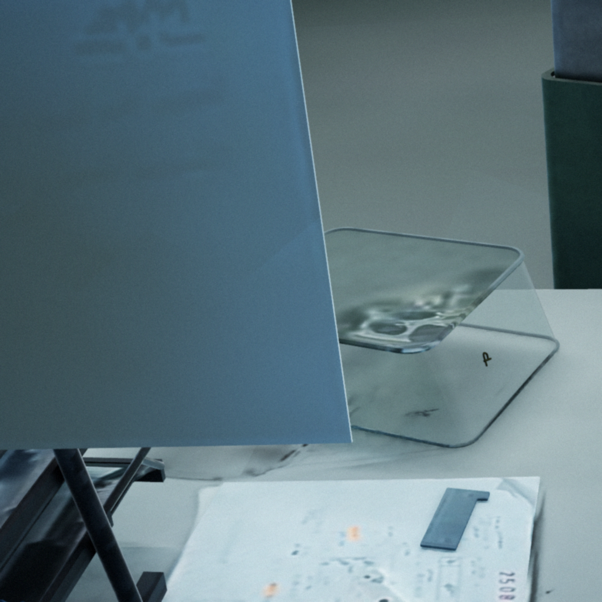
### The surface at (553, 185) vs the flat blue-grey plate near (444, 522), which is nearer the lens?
the flat blue-grey plate near (444, 522)

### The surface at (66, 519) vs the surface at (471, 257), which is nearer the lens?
the surface at (66, 519)

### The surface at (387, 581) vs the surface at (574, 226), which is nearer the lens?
the surface at (387, 581)

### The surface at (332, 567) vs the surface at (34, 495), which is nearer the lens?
the surface at (34, 495)

